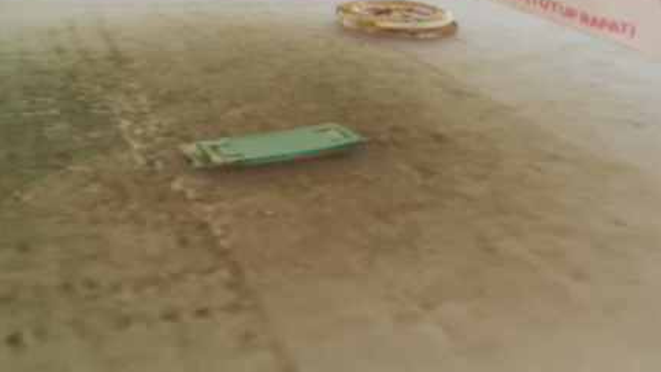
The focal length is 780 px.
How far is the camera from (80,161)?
0.442 feet

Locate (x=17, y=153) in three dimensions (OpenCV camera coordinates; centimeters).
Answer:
(-5.4, -0.6, 13.6)

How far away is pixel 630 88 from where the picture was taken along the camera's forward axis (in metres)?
0.201

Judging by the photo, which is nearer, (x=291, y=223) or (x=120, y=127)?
(x=291, y=223)

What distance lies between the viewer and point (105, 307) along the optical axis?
0.093 m

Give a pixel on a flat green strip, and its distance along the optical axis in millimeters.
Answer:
(328,139), 144 millimeters

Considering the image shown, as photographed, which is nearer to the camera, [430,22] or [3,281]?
[3,281]

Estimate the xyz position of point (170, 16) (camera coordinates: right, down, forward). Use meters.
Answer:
(-0.051, -0.055, 0.253)

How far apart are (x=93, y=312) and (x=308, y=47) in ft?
0.473

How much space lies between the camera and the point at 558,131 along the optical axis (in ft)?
0.543

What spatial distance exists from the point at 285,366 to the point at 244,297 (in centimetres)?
1.5

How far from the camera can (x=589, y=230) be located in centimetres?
12.1

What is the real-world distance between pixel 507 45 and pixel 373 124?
0.312ft

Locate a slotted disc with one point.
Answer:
(427,11)

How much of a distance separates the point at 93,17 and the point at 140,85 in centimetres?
7.7

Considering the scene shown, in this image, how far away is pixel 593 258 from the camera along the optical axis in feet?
0.369

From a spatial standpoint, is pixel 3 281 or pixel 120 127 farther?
pixel 120 127

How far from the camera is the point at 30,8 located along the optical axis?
0.818 feet

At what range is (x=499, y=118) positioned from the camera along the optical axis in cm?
17.2
